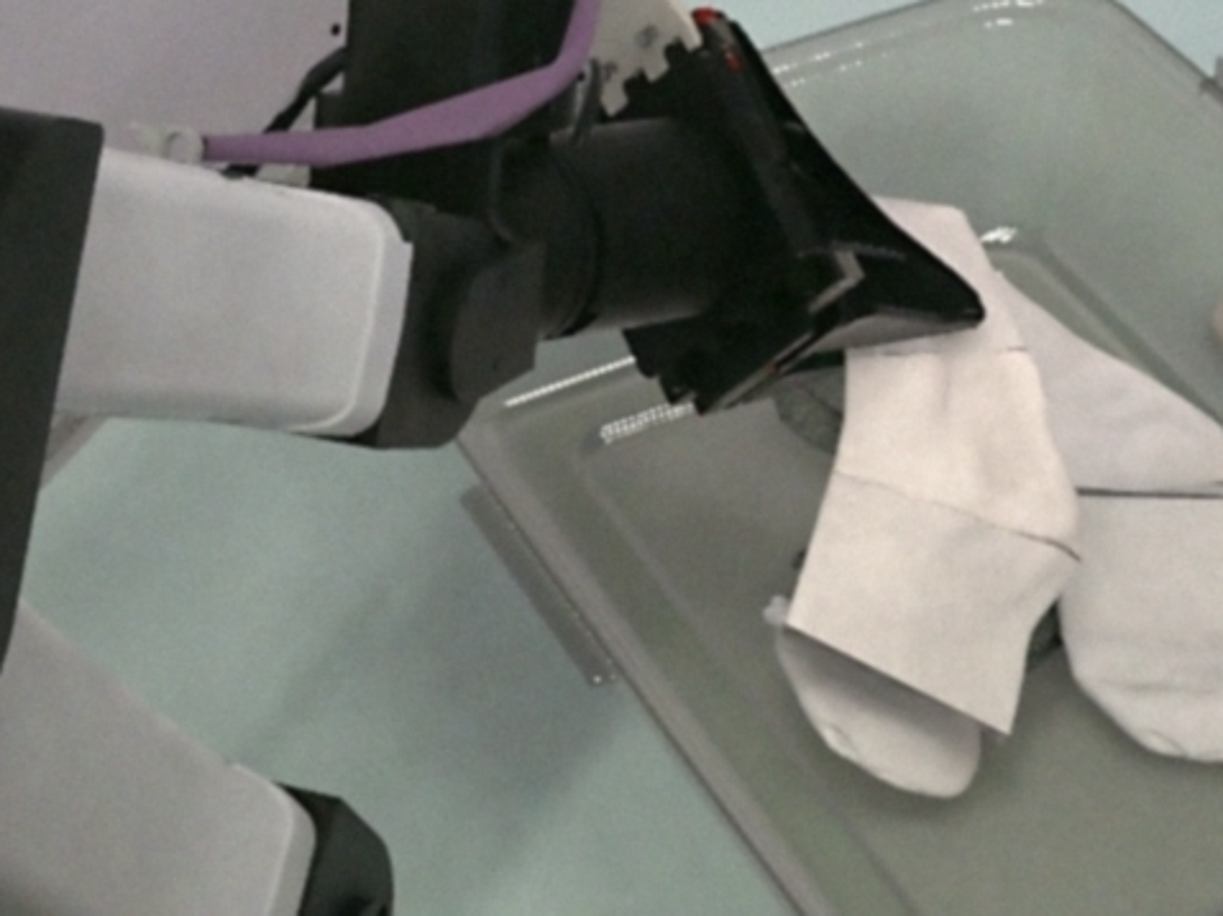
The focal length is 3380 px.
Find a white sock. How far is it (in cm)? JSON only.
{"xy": [955, 528], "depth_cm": 100.3}
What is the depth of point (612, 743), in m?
1.054
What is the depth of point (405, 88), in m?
0.855
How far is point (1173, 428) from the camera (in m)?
1.132
